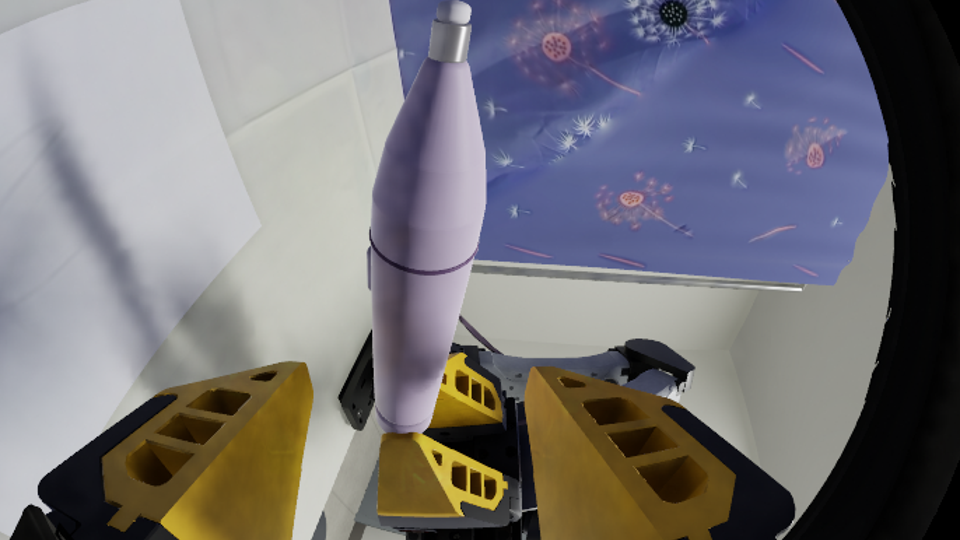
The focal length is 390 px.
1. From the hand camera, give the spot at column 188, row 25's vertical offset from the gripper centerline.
Target offset 120 millimetres up.
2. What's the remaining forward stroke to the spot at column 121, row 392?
40 millimetres more.
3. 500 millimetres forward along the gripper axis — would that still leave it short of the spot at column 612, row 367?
No
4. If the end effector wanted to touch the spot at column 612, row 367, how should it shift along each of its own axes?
Move 229 millimetres to the right, 257 millimetres down and 246 millimetres forward.
